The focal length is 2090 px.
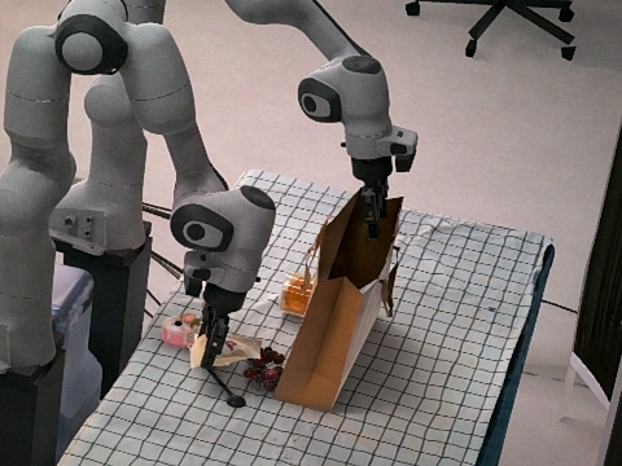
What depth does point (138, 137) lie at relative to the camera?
13.422ft

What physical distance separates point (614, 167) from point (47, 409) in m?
1.626

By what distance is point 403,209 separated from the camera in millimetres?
4582

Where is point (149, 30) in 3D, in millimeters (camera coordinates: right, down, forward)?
(-271, -340, 3495)

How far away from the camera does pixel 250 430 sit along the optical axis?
3.716 meters

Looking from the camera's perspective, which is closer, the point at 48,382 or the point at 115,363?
the point at 48,382

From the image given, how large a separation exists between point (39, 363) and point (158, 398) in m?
0.225

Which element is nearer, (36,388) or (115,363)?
(36,388)

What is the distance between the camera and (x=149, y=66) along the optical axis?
3488 mm

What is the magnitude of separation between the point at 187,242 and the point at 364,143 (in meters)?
0.398

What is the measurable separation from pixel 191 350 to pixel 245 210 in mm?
327

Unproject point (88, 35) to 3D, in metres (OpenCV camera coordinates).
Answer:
(-0.364, -0.324, 3.414)

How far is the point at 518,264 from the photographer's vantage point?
442.2 centimetres

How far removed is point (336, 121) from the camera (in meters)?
3.812

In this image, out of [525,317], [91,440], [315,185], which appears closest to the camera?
[91,440]

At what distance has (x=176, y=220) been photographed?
3.627 metres

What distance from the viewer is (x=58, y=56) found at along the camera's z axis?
11.283 ft
